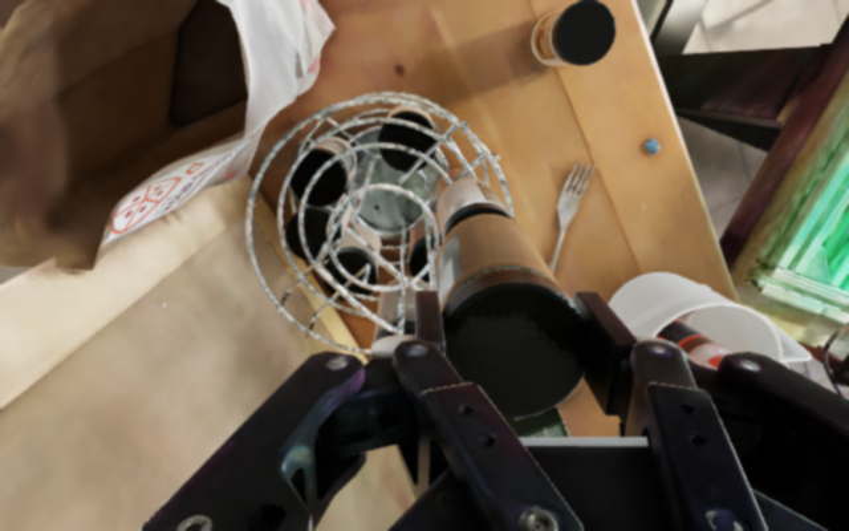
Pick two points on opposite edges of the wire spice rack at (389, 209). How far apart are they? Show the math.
Real size ≈ 18.2 cm
Edge pixels: (275, 307), (454, 115)
Size in the image = √((454 − 275)² + (307 − 115)²) = 262 px
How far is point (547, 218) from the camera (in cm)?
52.6
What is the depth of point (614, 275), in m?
0.55
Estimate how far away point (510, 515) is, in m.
0.07
